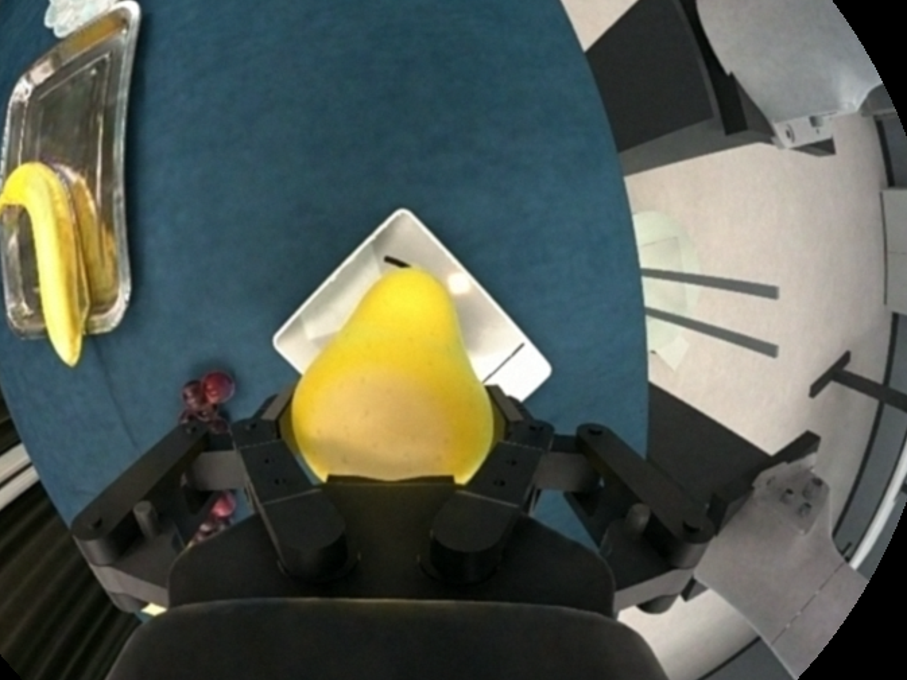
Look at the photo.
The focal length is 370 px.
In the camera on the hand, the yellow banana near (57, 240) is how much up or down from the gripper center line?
3.4 in up
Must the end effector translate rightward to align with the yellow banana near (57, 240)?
nope
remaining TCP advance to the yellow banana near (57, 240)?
1.3 in
